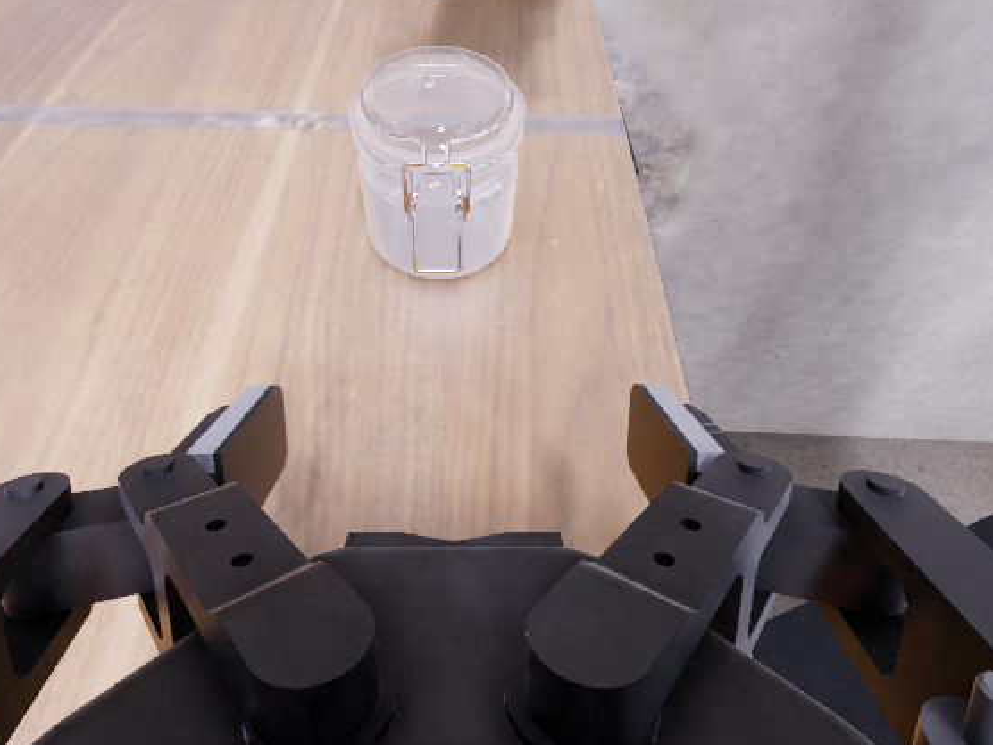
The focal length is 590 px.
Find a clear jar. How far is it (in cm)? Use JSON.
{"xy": [427, 120], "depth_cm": 24.5}
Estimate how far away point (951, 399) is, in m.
1.074
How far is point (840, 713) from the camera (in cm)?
49.6
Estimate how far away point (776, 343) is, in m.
0.962
